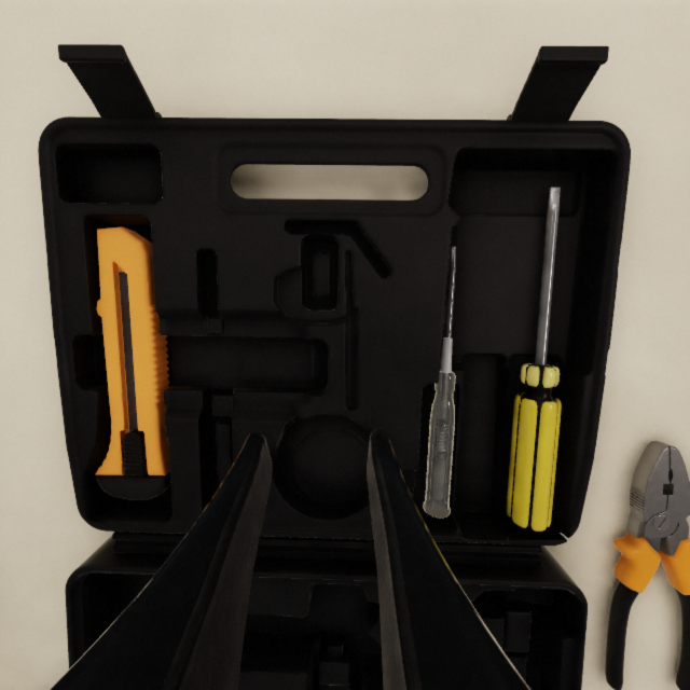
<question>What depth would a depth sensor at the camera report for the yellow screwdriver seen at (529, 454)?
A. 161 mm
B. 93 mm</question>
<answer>A</answer>
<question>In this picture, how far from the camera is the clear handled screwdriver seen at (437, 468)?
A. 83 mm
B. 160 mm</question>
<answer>B</answer>
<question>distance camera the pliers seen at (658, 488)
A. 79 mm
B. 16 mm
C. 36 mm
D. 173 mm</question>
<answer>D</answer>
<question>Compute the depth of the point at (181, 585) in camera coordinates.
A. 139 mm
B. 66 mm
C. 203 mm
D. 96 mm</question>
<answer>B</answer>
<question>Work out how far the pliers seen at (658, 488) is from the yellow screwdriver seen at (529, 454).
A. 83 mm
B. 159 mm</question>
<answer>A</answer>
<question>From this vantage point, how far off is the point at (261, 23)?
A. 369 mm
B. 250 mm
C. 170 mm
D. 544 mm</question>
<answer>C</answer>
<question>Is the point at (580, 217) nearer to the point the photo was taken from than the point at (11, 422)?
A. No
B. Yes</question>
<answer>B</answer>
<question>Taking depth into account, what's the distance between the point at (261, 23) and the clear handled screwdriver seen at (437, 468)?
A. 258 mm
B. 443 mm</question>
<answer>A</answer>
